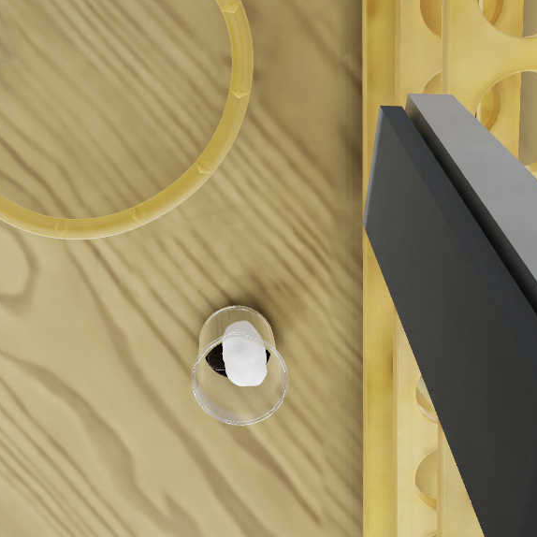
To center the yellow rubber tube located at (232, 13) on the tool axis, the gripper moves 0.021 meters to the right and 0.054 meters down.
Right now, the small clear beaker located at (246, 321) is 0.291 meters from the gripper tips.
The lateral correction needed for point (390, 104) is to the right.
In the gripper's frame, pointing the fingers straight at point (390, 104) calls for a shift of 0.084 meters to the right and 0.083 meters down.
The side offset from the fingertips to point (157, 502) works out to 0.006 meters to the left.
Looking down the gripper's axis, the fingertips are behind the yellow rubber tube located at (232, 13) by 0.281 meters.
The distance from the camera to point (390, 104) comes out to 0.347 meters.
